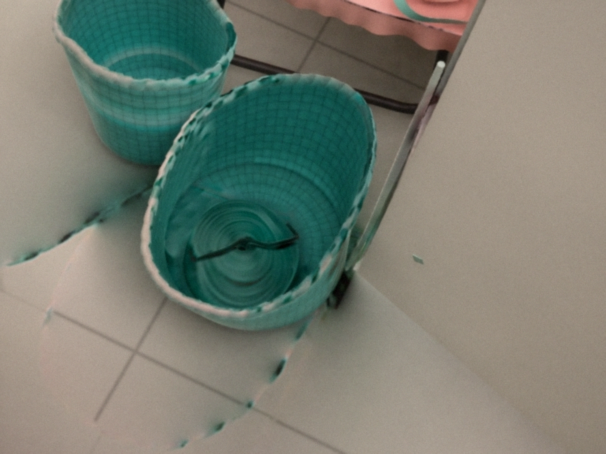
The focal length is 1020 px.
The teal woven basket at <313, 149> sits 5 feet from the camera.
In camera coordinates, pixel <214, 333> has a depth of 5 feet.
Pixel <549, 388> sits 4 feet from the camera.
The range from the camera to pixel <332, 117> is 5 feet.
